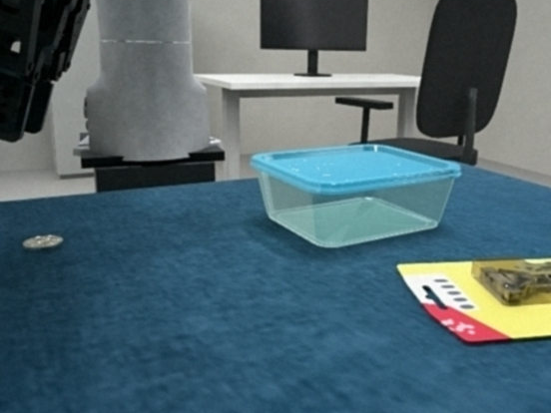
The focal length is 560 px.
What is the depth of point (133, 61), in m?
0.663
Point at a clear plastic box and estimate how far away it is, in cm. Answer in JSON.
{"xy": [394, 211], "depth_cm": 42.9}
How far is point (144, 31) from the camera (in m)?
0.657
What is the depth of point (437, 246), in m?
0.423
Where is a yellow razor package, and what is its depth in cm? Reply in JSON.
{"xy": [508, 293], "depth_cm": 31.8}
